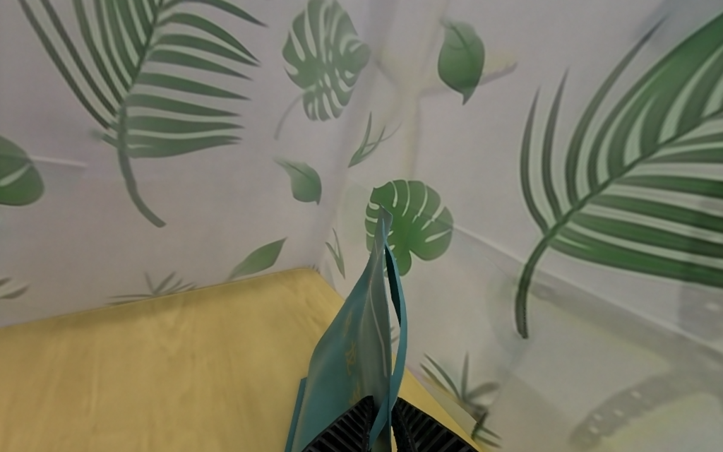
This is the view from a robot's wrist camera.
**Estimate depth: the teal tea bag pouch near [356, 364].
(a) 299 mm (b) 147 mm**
b

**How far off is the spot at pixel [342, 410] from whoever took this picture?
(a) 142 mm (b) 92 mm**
a

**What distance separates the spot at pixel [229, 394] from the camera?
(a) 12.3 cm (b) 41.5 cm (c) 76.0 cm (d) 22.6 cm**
d

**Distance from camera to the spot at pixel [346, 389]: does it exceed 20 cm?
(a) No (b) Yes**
a

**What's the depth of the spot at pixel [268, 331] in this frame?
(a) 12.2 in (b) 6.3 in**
a

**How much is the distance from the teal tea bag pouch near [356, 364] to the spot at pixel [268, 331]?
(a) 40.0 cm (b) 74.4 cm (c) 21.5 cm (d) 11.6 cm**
c

